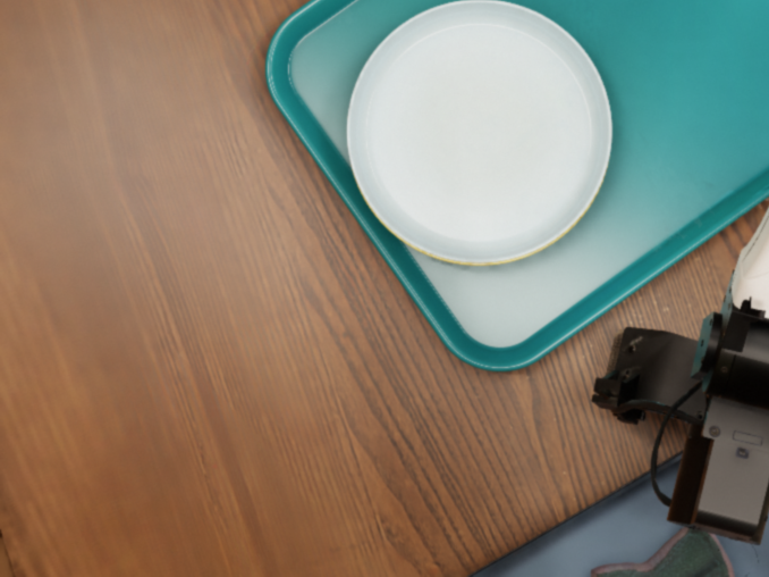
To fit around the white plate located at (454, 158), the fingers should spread 0.18 m.
